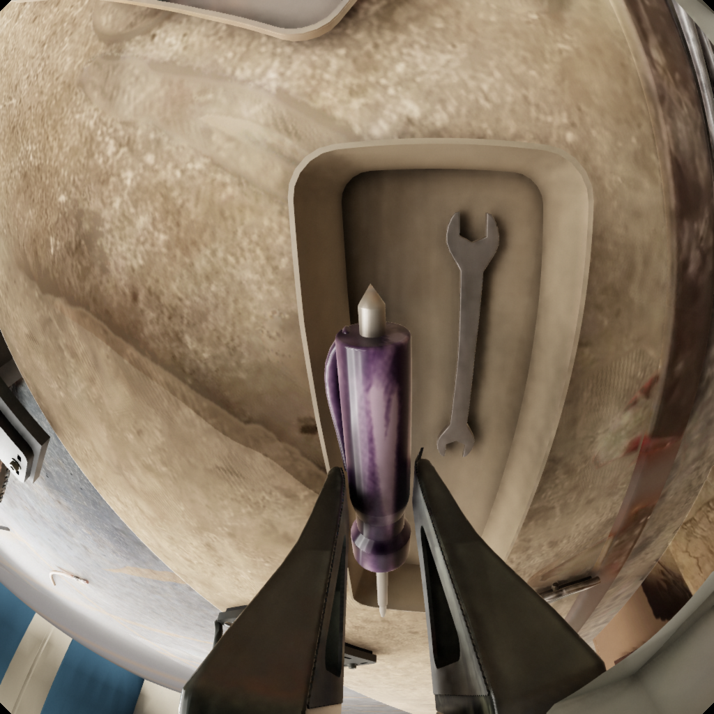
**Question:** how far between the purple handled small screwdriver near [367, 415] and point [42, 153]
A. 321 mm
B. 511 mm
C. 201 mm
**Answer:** C

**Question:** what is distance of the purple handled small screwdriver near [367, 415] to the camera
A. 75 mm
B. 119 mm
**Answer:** A

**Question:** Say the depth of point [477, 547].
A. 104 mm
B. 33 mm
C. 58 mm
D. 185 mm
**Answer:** C

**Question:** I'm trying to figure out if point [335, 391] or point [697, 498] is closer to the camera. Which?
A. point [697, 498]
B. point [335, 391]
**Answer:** B

